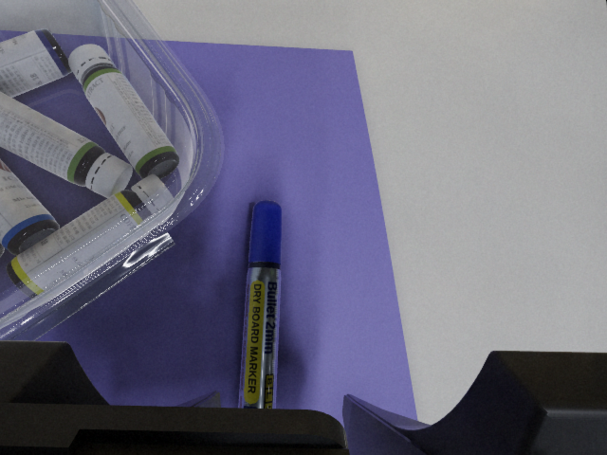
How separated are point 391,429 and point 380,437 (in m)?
0.011

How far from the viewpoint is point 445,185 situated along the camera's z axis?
0.249m

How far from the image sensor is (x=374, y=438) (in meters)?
0.104

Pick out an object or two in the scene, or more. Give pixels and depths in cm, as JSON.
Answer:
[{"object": "marker", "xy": [266, 312], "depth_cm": 17.4}]

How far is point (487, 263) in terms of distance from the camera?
243 mm

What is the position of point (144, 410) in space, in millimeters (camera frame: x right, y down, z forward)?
(-18, 21, 38)

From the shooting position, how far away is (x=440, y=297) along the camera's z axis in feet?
0.747

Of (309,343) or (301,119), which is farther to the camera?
(301,119)

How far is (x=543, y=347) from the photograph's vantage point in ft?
0.785

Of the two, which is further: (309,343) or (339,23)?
(339,23)

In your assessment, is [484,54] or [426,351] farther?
[484,54]

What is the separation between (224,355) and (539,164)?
270 mm

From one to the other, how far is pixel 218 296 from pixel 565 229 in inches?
10.12

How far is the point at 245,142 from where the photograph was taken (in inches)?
8.43

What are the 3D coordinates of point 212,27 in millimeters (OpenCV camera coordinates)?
(-62, -136, 230)

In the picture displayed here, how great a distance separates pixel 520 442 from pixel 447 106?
0.263m

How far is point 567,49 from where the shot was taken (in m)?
0.318

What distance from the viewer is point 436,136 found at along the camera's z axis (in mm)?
258
